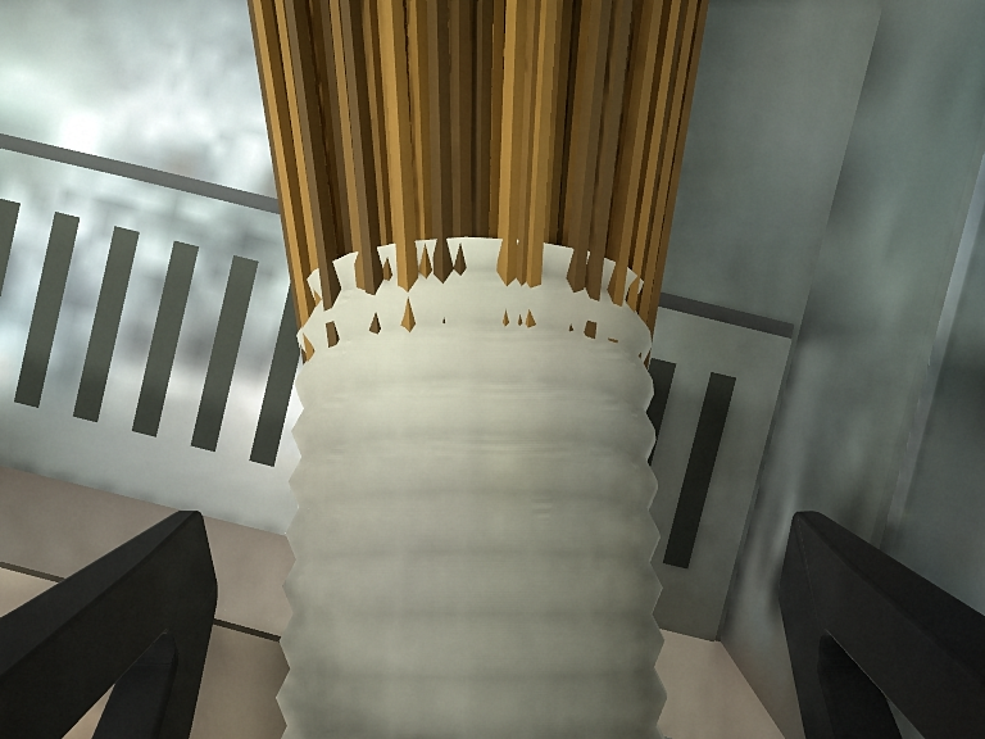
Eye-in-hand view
(1) how far in front of the tool tip is the surface at (101,40), along the approach
Measure in centimetres.
Solution: 10.5
(2) Can you tell how far the surface at (859,13) is from the camera in centimetres?
Solution: 18.3
(3) What's the left-right and up-down distance between where the gripper is pointing and the surface at (859,13) in centimetres?
Solution: 7.0 to the right and 4.6 up
(4) does the gripper need to shift right to line up with the surface at (101,40)
Reply YES or NO.
Solution: NO
